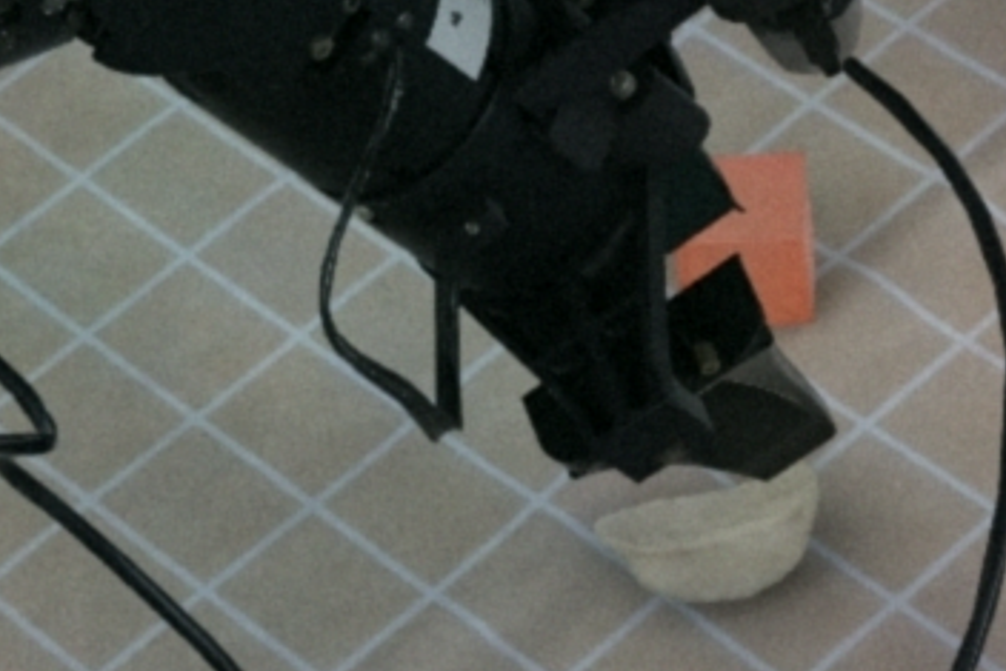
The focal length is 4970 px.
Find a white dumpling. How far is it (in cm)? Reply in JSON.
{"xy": [773, 532], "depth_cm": 127.7}
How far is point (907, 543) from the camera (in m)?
1.297
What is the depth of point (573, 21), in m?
1.003
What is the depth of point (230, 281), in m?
1.395
